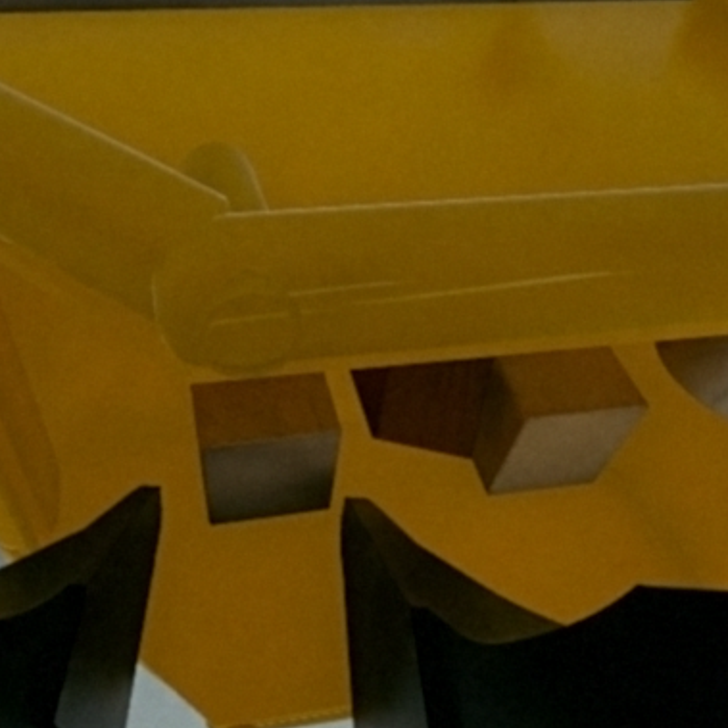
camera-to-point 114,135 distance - 8 centimeters
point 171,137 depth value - 8 centimeters
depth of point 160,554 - 15 centimeters
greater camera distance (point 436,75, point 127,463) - point 127,463
